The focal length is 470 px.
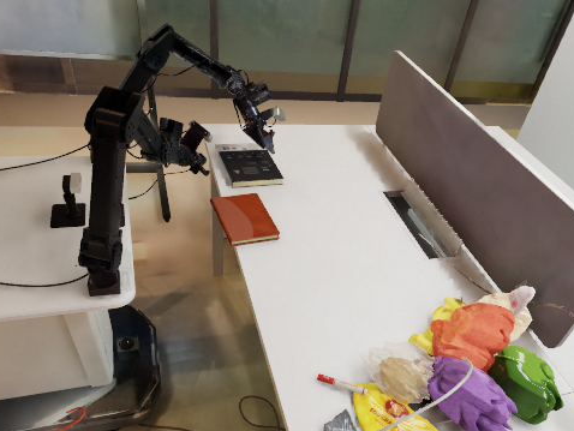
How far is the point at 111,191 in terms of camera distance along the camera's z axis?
3.527 feet

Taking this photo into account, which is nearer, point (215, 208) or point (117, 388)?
point (215, 208)

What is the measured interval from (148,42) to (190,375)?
1170 millimetres

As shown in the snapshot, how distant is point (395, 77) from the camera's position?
1.835 metres

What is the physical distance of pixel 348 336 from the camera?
1.104 m

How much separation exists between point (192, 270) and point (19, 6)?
1358mm

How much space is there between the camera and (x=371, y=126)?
2113 mm

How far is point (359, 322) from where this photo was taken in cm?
114.7

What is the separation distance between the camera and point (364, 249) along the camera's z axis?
4.584ft

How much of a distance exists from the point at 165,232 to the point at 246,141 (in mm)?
936

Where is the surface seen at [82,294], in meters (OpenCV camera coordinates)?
(-0.476, 0.198, 1.143)

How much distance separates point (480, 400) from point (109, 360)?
1257 millimetres

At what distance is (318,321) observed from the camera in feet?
3.736

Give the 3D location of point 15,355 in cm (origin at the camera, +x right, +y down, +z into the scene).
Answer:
(-81.4, 43.7, 145.1)

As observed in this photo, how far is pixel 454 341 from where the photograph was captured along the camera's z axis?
3.334ft

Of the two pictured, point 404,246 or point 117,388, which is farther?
point 117,388
